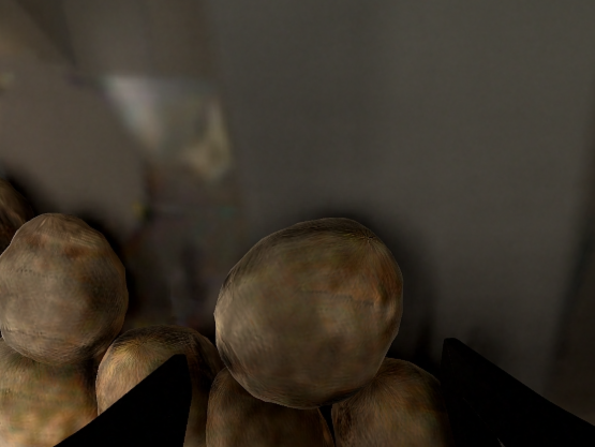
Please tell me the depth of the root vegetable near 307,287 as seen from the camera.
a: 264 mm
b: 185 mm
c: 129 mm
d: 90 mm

d

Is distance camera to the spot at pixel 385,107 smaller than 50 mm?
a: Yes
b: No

b

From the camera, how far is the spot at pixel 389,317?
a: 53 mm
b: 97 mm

b

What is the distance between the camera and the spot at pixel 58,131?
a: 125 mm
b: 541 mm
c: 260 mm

a

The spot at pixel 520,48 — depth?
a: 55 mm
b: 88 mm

b

